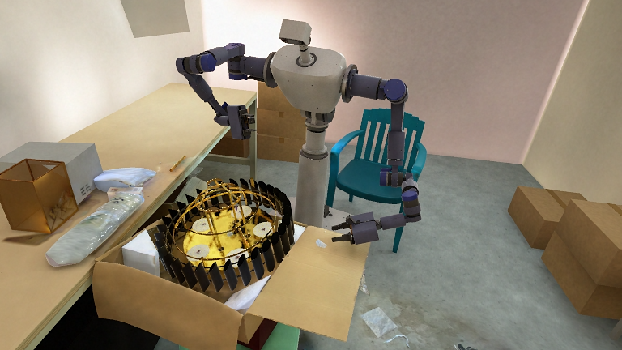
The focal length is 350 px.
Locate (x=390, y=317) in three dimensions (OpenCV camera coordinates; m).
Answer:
(0.452, 0.805, 1.984)

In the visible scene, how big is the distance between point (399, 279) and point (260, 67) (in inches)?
60.87

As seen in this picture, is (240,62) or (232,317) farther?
(240,62)

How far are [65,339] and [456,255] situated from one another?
2.279 metres

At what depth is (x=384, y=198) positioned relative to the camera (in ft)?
7.380

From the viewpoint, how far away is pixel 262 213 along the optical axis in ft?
4.656

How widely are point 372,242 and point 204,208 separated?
1564 millimetres

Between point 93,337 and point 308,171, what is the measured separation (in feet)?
3.820

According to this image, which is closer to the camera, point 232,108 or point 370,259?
point 232,108

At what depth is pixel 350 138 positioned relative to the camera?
2.541 m

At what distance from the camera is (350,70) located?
147.8cm

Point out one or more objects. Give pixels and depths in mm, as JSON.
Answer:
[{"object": "teal chair", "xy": [349, 179], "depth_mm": 2445}, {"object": "white pouch", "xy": [134, 174], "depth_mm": 1453}, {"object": "transparent amber container", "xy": [22, 205], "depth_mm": 1134}]

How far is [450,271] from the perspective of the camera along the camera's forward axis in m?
2.351

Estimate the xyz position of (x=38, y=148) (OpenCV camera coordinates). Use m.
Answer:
(-1.042, -0.101, 1.340)

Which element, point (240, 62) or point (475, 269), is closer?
point (240, 62)

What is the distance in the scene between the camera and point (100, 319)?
1286 millimetres

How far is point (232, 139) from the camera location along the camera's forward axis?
3.380 m

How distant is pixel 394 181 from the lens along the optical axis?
1.528 metres
